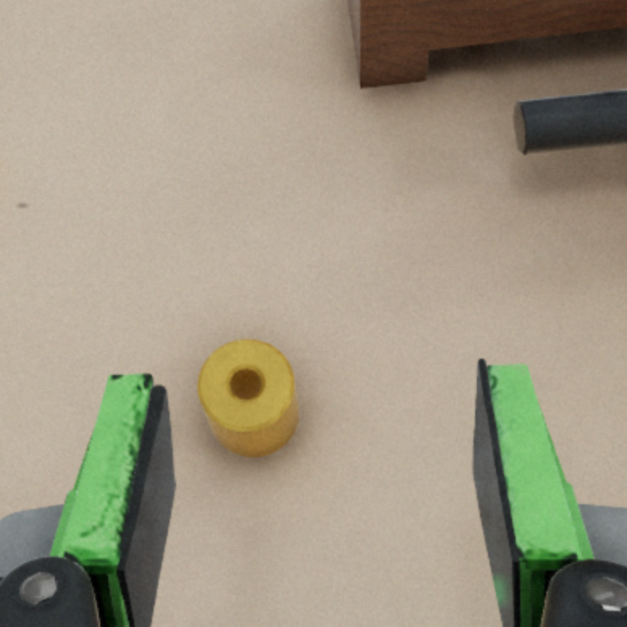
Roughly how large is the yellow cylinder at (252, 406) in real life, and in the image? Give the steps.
Real span ≈ 3.3 cm
Edge pixels: (231, 341), (268, 453)
Span in the image = sqrt((268 - 231)^2 + (453 - 341)^2) = 118 px
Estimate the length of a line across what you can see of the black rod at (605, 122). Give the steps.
Real span ≈ 1.5 cm
Edge pixels: (602, 92), (608, 146)
Span in the image = sqrt((608 - 602)^2 + (146 - 92)^2) = 54 px
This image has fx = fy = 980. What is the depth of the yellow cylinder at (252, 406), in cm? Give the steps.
Distance from the camera = focal length * real span / span in the image = 980 * 3.3 / 118 = 27.4 cm
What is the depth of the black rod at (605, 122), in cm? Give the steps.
Distance from the camera = focal length * real span / span in the image = 980 * 1.5 / 54 = 27.2 cm
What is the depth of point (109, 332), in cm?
30.1
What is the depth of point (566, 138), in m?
0.272
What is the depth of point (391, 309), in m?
0.290
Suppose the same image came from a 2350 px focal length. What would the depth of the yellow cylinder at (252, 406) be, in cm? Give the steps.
Distance from the camera = focal length * real span / span in the image = 2350 * 3.3 / 118 = 65.7 cm
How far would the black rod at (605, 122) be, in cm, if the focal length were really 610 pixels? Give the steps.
Distance from the camera = focal length * real span / span in the image = 610 * 1.5 / 54 = 16.9 cm
